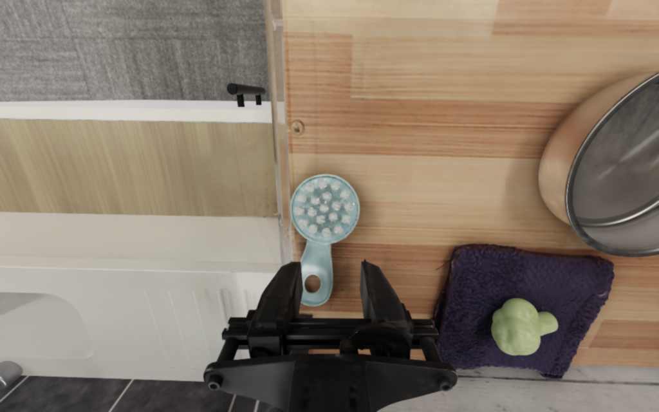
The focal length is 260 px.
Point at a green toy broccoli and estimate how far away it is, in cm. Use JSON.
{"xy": [521, 335], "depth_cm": 16.3}
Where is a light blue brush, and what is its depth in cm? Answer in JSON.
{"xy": [322, 221], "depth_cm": 14.2}
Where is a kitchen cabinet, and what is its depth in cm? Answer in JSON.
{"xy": [144, 113], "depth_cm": 26.5}
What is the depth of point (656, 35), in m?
0.131
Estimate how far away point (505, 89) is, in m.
0.142
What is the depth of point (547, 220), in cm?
17.1
